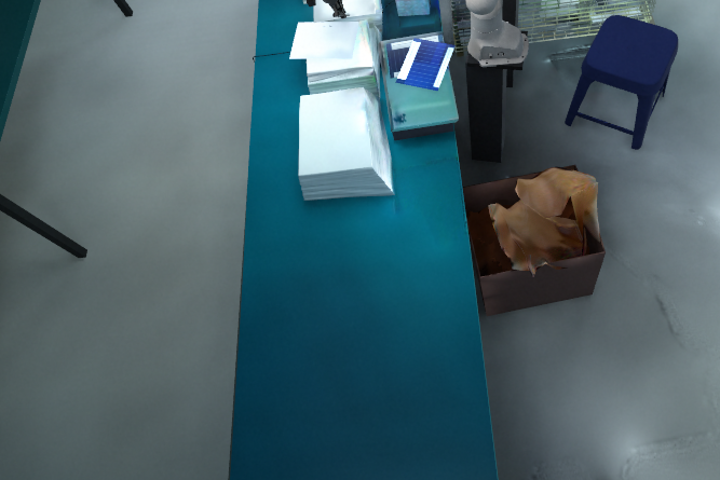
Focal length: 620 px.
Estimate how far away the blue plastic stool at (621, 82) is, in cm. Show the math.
True size ≈ 47.2 cm
Opposite edges: (607, 126), (642, 21)
Size in the image = √((642 − 607)² + (126 − 21)²) = 111 px
Depth = focal length × true size / size in the image = 620 × 47.2 / 111 = 263.6 cm
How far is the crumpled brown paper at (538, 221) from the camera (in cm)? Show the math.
True size ≈ 38.8 cm
Opposite edges: (497, 239), (596, 197)
Size in the image = √((596 − 497)² + (239 − 197)²) = 108 px
Depth = focal length × true size / size in the image = 620 × 38.8 / 108 = 222.7 cm
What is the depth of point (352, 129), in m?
2.103
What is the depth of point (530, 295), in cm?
244.1
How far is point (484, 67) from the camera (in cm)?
228.7
